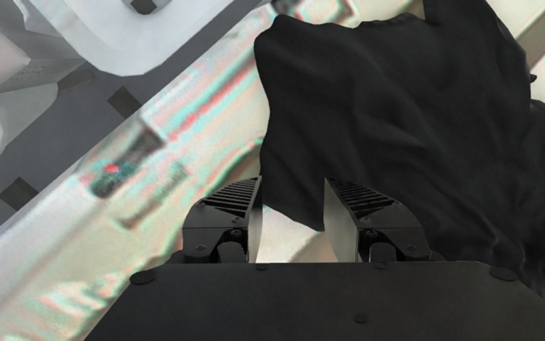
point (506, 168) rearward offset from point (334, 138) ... 4.4 cm.
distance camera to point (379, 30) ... 24.0 cm.
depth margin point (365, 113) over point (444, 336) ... 16.6 cm.
